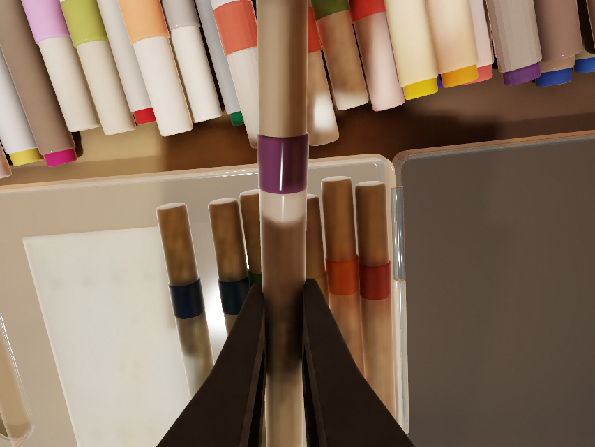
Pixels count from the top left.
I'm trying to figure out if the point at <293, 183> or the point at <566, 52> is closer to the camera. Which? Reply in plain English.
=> Closer: the point at <293, 183>
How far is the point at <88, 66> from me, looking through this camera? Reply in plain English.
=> It's about 0.122 meters away.
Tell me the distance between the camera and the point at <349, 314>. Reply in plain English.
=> About 0.141 meters.
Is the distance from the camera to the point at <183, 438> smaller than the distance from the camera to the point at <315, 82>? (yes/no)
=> Yes.
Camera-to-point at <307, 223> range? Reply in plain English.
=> It's about 0.133 meters away.
